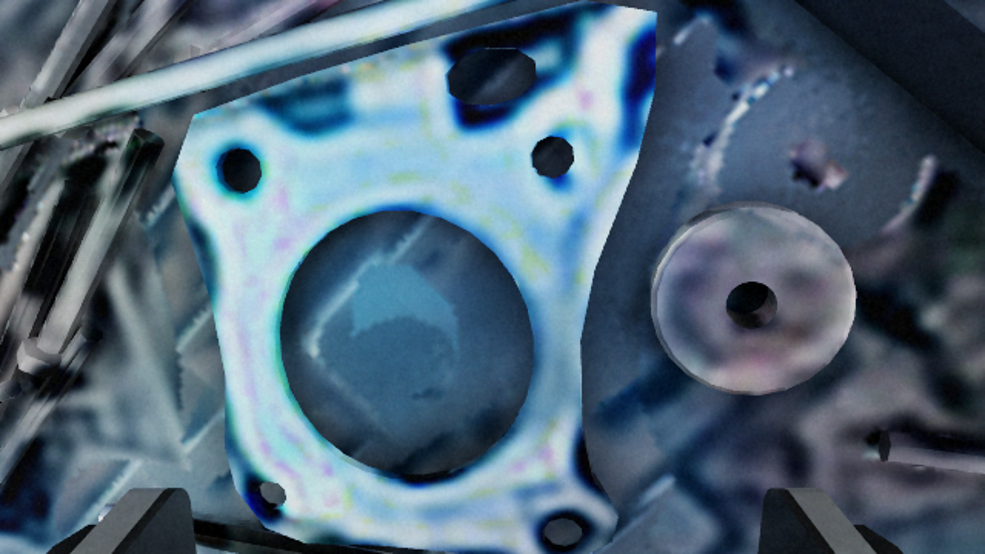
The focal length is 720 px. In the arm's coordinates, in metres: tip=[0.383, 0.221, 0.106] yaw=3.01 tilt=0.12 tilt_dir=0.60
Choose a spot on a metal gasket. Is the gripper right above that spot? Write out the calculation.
Metal gasket: at (404, 156)
Spot straight below the gripper: (488, 458)
Error right in the image ≈ -0.015 m
Error up in the image ≈ 0.053 m
Image right, in the arm's axes = (cos(yaw), sin(yaw)) = (cos(3.01), sin(3.01)) = (-0.991, 0.131)
Image up, in the arm's axes = (-sin(yaw), cos(yaw)) = (-0.131, -0.991)
Move = error right × image right + error up × image up = -0.015 × (-0.991, 0.131) + 0.053 × (-0.131, -0.991) = (0.008, -0.054) m
Goal = tip + move = (0.383, 0.221) + (0.008, -0.054) = (0.391, 0.167) m
Length of the move = √(0.008² + (-0.054)²) = 0.055 m
Lined up (within 0.02 m)? 0.055 ≥ 0.02, so no
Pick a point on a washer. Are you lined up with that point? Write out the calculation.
Washer: at (685, 268)
Spot straight below the gripper: (488, 458)
Error right in the image ≈ 0.031 m
Error up in the image ≈ 0.036 m
Image right, in the arm's axes = (cos(yaw), sin(yaw)) = (cos(3.01), sin(3.01)) = (-0.991, 0.131)
Image up, in the arm's axes = (-sin(yaw), cos(yaw)) = (-0.131, -0.991)
Move = error right × image right + error up × image up = 0.031 × (-0.991, 0.131) + 0.036 × (-0.131, -0.991) = (-0.035, -0.032) m
Goal = tip + move = (0.383, 0.221) + (-0.035, -0.032) = (0.348, 0.189) m
Length of the move = √((-0.035)² + (-0.032)²) = 0.047 m
Lined up (within 0.02 m)? 0.047 ≥ 0.02, so no
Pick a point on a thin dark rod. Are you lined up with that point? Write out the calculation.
Thin dark rod: at (941, 451)
Spot straight below the gripper: (488, 458)
Error right in the image ≈ 0.076 m
Error up in the image ≈ 0.007 m
Image right, in the arm's axes = (cos(yaw), sin(yaw)) = (cos(3.01), sin(3.01)) = (-0.991, 0.131)
Image up, in the arm's axes = (-sin(yaw), cos(yaw)) = (-0.131, -0.991)
Move = error right × image right + error up × image up = 0.076 × (-0.991, 0.131) + 0.007 × (-0.131, -0.991) = (-0.076, 0.003) m
Goal = tip + move = (0.383, 0.221) + (-0.076, 0.003) = (0.307, 0.224) m
Length of the move = √((-0.076)² + 0.003²) = 0.076 m
Lined up (within 0.02 m)? 0.076 ≥ 0.02, so no
